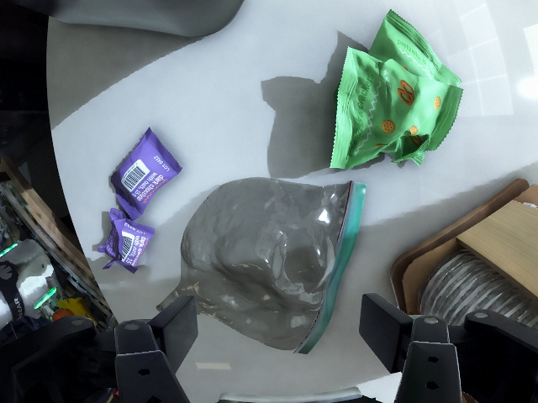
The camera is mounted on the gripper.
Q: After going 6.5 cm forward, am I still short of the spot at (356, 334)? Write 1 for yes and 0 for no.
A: 1
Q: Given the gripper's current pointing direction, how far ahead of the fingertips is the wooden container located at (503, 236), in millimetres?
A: In the pointing direction, the distance still to close between the jaws and the wooden container located at (503, 236) is 25 mm.
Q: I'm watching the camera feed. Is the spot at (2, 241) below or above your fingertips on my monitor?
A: In the 2D image, the spot at (2, 241) is above the fingertips.
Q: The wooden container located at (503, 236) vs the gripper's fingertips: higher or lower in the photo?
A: In the photo, the wooden container located at (503, 236) appears higher than the gripper's fingertips.
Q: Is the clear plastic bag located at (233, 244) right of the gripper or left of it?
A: For alignment with the clear plastic bag located at (233, 244), the direction of travel is left.
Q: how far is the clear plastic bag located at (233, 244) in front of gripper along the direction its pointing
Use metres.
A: Counting only the direction the gripper points, the clear plastic bag located at (233, 244) is ahead of the jaw tips by 0.056 m.
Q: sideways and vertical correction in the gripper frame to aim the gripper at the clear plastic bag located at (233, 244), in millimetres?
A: In the gripper frame, pointing the fingers straight at the clear plastic bag located at (233, 244) calls for a shift of 30 mm to the left and 26 mm up.
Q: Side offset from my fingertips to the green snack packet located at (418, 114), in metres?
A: In the left-right direction, the green snack packet located at (418, 114) is displaced from the claw by 0.097 m to the right.
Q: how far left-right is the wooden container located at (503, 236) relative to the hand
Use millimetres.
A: Centering the tool tip on the wooden container located at (503, 236) calls for a sideways translation of 195 mm to the right.
